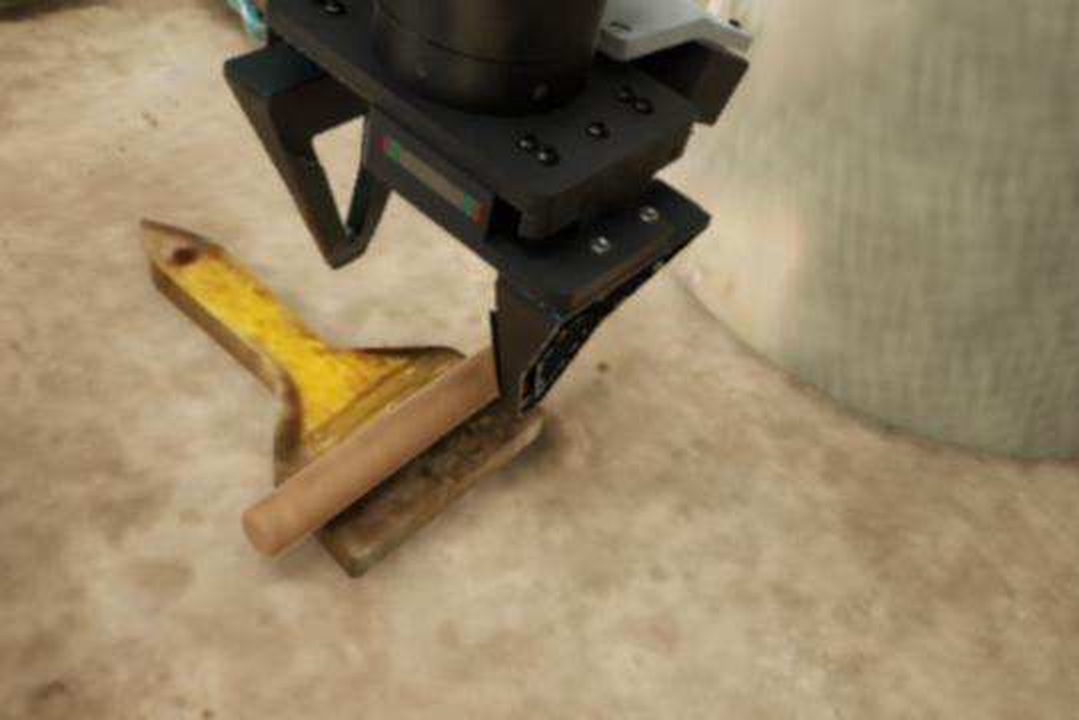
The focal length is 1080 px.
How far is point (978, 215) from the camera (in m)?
0.41
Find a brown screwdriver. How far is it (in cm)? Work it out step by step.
Pixel: (272, 523)
Edge pixels: (360, 430), (391, 472)
Span in the image = √((391 − 360)² + (472 − 430)²) = 52 px
Actual span ≈ 1.8 cm
Distance = focal length × actual span ÷ span in the image = 1080 × 1.8 ÷ 52 = 37.4 cm
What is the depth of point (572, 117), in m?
0.27
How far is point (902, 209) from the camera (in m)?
0.43
